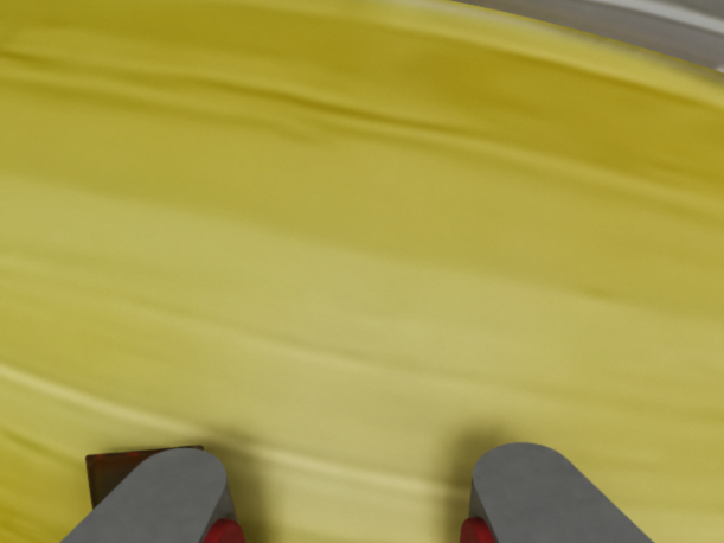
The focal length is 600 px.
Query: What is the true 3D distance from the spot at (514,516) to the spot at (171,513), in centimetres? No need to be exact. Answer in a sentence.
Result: In the real scene, the spot at (514,516) and the spot at (171,513) are separated by 6 centimetres, point to point.
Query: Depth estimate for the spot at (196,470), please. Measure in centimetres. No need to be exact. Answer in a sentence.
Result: The z-distance from the camera to the spot at (196,470) is 11 centimetres.
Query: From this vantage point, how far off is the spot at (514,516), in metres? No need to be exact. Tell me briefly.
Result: The depth of the spot at (514,516) is 0.09 metres.
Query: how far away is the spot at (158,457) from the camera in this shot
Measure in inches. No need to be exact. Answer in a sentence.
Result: Looking through the camera, the spot at (158,457) is about 4 inches away.
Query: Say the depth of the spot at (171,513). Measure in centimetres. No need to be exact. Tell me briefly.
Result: The spot at (171,513) is at a depth of 10 centimetres.
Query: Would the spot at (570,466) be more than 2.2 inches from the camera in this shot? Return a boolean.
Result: True
